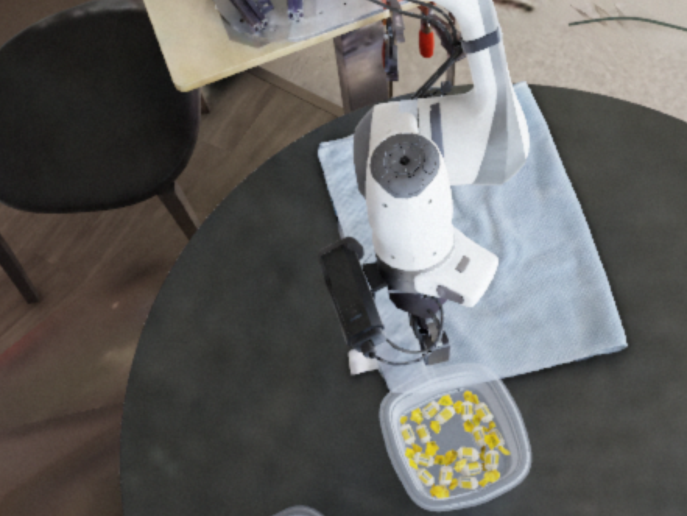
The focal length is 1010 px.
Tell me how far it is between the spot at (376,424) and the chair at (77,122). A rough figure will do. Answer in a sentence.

The Euclidean distance from the spot at (376,424) to the chair at (77,122) measures 0.9 m.

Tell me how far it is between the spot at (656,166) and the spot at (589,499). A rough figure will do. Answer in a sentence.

The Euclidean distance from the spot at (656,166) to the spot at (589,499) measures 0.5 m.

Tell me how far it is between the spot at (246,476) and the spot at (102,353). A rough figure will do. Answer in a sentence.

The Euclidean distance from the spot at (246,476) to the spot at (102,353) measures 1.0 m.

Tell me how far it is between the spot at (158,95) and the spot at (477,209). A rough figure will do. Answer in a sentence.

The Euclidean distance from the spot at (158,95) to the spot at (477,209) measures 0.8 m.

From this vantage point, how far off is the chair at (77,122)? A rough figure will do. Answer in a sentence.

The depth at the chair at (77,122) is 1.9 m.

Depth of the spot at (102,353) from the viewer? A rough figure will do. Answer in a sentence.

In this image, the depth of the spot at (102,353) is roughly 2.2 m.

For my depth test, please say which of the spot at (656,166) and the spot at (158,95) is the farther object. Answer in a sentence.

Between the spot at (656,166) and the spot at (158,95), the one lying at greater depth is the spot at (158,95).

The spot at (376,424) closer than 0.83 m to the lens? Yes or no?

No

